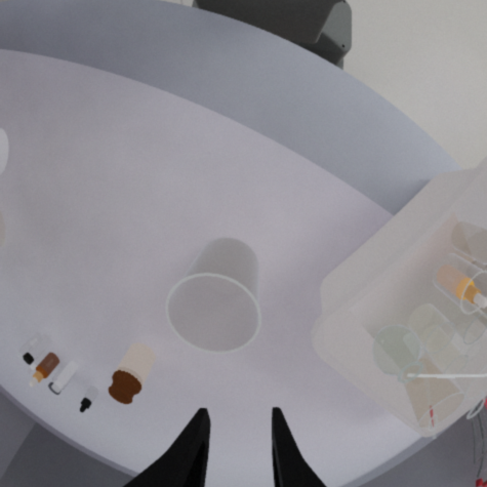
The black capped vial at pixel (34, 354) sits 41.9 cm from the gripper's fingertips.
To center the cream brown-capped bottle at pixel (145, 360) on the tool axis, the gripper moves 14.4 cm to the left and 13.1 cm down.
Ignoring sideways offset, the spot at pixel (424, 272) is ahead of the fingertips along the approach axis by 17.7 cm.
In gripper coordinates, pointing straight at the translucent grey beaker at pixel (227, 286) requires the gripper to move down.
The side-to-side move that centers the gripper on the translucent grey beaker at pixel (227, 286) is 2.9 cm to the left.
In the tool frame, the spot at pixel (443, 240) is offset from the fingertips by 23.6 cm to the right, 2.6 cm up and 17.8 cm forward.
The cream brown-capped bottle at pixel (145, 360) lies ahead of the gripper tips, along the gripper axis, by 15.0 cm.
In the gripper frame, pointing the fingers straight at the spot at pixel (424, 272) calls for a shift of 21.5 cm to the right and 1.6 cm down.
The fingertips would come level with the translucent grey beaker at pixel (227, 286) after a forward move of 17.8 cm.
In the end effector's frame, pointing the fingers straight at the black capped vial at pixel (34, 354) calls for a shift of 36.9 cm to the left and 15.4 cm down.
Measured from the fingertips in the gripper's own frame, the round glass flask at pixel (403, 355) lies 16.7 cm to the right, 8.7 cm down and 11.2 cm forward.
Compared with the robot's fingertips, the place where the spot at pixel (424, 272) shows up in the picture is higher.
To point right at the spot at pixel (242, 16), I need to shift 1.5 cm to the left and 30.6 cm up.
